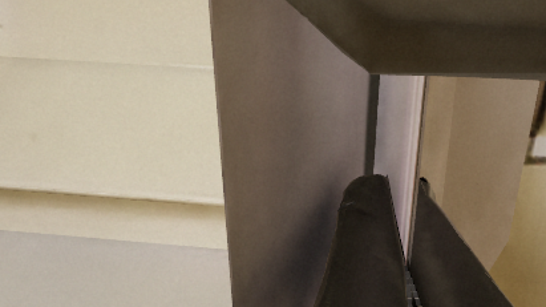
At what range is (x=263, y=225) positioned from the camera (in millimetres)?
87

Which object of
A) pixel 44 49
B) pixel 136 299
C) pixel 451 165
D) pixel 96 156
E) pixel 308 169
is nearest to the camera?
pixel 308 169

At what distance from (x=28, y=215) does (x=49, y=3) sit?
0.137 m

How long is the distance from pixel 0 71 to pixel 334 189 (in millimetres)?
349

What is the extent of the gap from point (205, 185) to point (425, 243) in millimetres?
273

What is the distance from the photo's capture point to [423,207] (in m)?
0.099

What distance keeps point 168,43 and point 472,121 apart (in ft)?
0.814

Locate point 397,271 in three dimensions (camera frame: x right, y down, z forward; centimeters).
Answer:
(1.1, 1.1, 8.5)

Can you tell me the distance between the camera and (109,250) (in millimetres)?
499

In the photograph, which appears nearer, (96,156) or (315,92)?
(315,92)

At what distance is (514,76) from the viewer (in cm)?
1.8

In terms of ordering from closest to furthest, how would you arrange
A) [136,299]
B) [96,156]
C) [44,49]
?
[96,156]
[44,49]
[136,299]

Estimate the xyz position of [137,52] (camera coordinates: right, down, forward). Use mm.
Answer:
(-61, -46, 425)

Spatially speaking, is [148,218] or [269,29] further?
[148,218]

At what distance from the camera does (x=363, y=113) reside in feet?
0.371

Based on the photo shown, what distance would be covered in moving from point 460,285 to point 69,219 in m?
0.437

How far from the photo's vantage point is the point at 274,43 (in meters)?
0.077

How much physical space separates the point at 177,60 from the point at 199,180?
0.268 feet

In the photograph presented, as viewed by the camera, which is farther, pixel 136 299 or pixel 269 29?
pixel 136 299

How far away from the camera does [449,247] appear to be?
90mm

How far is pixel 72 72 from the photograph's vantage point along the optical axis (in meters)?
0.426

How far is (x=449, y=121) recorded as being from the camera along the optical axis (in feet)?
0.577

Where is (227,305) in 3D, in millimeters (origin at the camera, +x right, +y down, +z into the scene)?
(-22, 75, 467)
